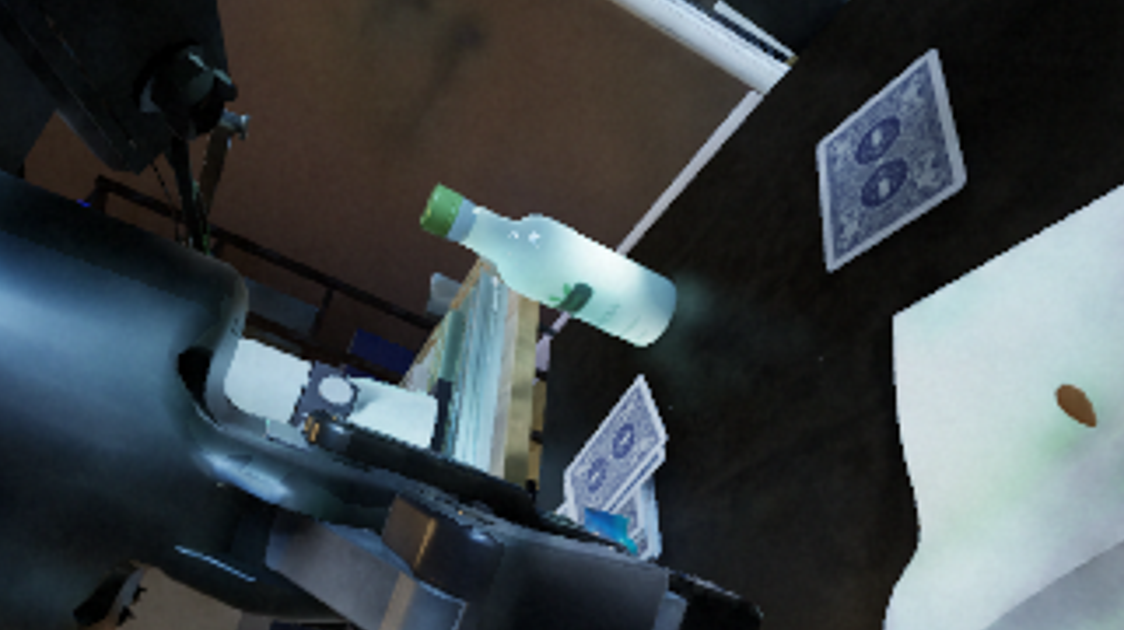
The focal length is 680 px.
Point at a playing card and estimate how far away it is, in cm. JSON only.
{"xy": [593, 477], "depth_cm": 40.9}
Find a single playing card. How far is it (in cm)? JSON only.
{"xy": [915, 127], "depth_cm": 29.0}
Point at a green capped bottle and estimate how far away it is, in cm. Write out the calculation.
Location: (537, 246)
Edge pixels: (457, 217), (668, 322)
Size in pixels = √((668 − 457)² + (322 − 217)²) = 236 px
Physical size ≈ 14.6 cm
Distance from the camera = focal length × physical size ÷ size in pixels = 680 × 14.6 ÷ 236 = 42.1 cm
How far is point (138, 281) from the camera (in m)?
0.10
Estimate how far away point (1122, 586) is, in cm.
15.6
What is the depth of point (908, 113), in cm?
29.7
